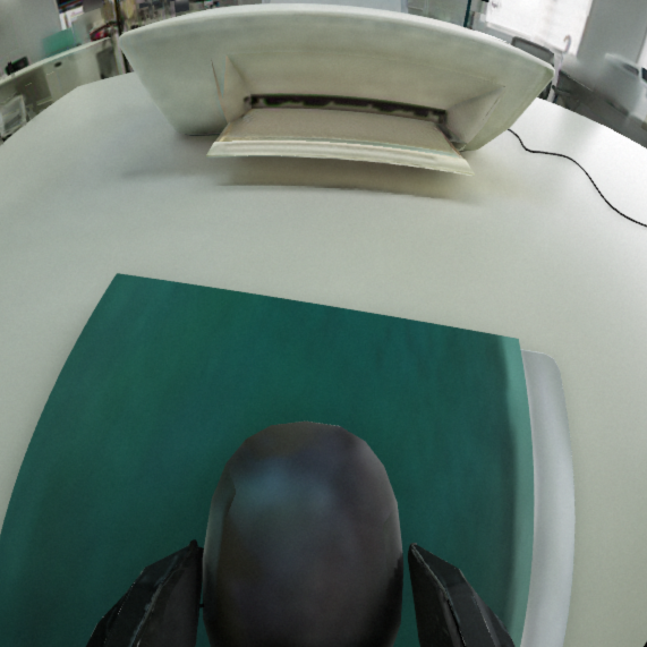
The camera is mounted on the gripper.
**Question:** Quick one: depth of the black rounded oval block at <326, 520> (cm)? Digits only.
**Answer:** 8.0

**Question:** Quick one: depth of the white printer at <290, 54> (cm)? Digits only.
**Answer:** 22.8

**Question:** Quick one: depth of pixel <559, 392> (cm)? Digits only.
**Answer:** 16.6

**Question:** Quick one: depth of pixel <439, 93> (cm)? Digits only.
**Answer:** 29.3

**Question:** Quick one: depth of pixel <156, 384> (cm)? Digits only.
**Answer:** 14.8

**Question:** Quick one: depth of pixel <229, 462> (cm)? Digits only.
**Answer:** 10.3

